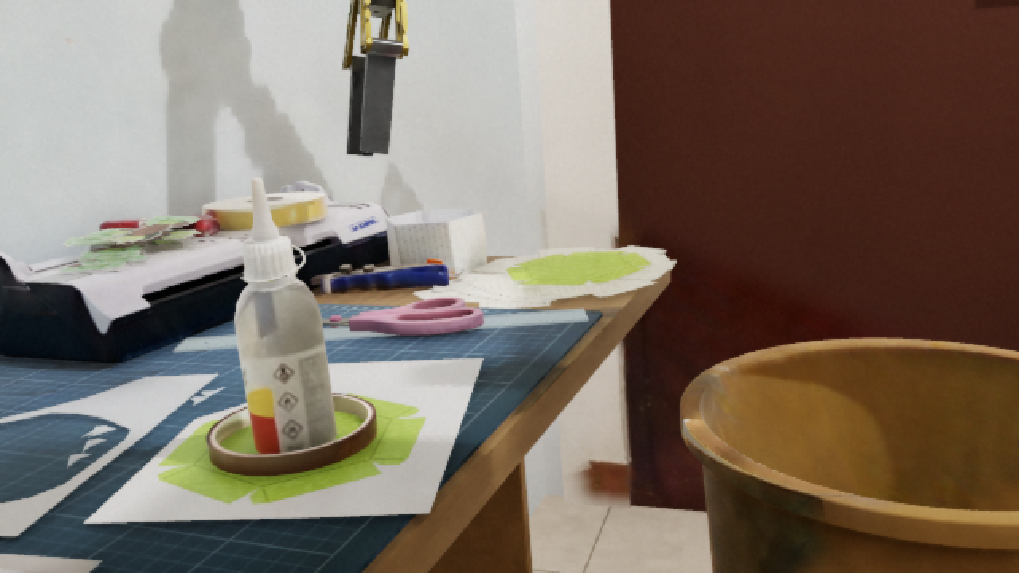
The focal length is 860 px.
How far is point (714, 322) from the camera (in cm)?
171.6
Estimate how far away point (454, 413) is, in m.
0.478
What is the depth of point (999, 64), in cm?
146.1
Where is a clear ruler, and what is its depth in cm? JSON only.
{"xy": [538, 317], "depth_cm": 66.0}
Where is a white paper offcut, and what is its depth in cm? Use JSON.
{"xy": [123, 408], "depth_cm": 52.5}
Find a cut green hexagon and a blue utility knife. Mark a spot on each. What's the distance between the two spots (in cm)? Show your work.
Cut green hexagon: at (559, 266), depth ≈ 82.6 cm
Blue utility knife: at (343, 279), depth ≈ 79.8 cm
Gap across the image ≈ 20.3 cm
Depth gap = 82.6 − 79.8 = 2.8 cm
Straight-line distance = √(gap across the image² + depth gap²) = √(20.3² + 2.8²) = 20.5 cm
